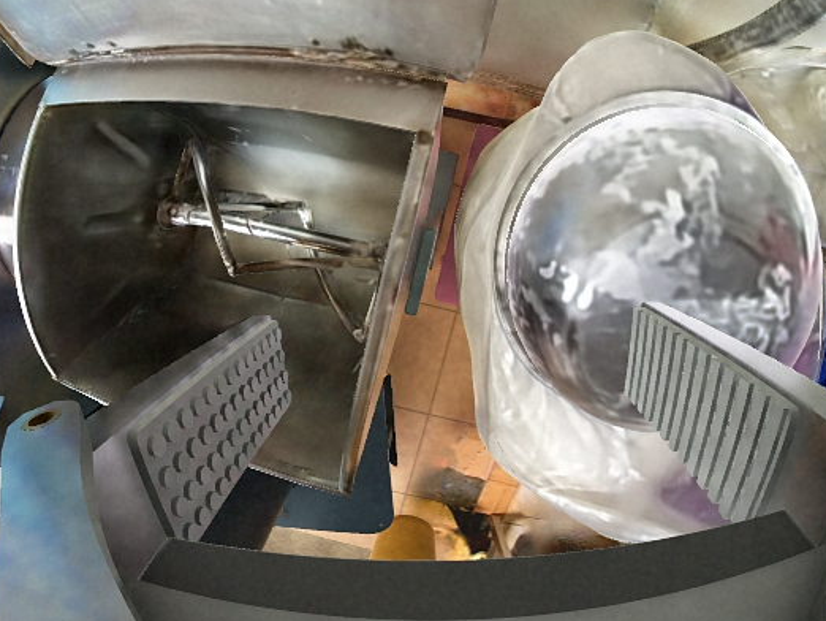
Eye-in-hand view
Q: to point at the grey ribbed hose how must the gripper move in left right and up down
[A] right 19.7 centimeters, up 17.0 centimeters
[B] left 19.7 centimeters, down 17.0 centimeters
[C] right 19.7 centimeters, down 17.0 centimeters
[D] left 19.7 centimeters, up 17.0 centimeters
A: [A] right 19.7 centimeters, up 17.0 centimeters
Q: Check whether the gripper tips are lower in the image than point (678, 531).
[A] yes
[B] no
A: [B] no
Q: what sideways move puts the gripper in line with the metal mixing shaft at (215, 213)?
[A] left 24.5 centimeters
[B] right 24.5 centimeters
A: [A] left 24.5 centimeters
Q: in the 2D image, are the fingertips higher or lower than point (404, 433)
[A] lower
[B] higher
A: [B] higher
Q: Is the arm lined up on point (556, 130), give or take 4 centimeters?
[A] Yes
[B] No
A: [B] No
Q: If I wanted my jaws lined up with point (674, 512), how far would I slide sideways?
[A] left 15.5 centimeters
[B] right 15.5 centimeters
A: [B] right 15.5 centimeters
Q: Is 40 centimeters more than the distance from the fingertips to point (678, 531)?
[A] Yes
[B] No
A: [A] Yes
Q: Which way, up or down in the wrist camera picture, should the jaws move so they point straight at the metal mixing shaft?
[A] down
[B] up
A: [B] up
